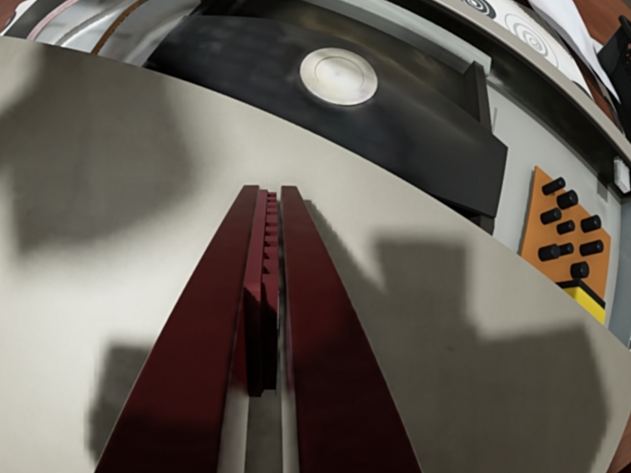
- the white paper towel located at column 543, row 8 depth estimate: 18.5 centimetres
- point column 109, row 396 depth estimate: 6.8 centimetres
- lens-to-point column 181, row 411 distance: 1.8 centimetres
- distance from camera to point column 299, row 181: 8.9 centimetres
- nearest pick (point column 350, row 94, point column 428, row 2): point column 350, row 94
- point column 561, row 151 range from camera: 15.5 centimetres
